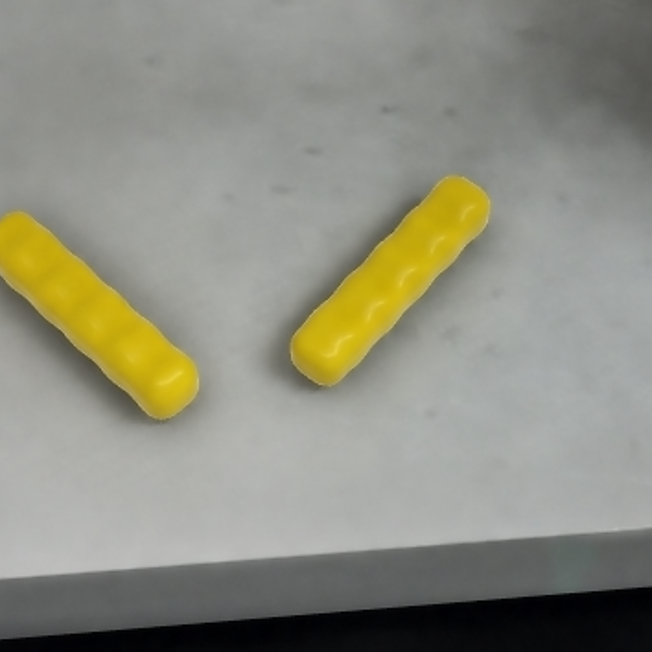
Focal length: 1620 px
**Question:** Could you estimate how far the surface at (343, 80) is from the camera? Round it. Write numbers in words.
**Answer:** thirty-five centimetres

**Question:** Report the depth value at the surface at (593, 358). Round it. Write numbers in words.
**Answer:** thirty-one centimetres

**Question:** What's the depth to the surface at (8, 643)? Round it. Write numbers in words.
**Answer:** thirty-four centimetres

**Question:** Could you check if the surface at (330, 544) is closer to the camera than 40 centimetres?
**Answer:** yes

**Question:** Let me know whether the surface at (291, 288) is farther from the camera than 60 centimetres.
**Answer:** no

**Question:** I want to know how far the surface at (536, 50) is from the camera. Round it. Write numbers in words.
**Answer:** thirty-five centimetres

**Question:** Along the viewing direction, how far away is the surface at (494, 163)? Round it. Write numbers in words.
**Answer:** thirty-four centimetres

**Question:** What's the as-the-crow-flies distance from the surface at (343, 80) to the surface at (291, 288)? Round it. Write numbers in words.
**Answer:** five centimetres

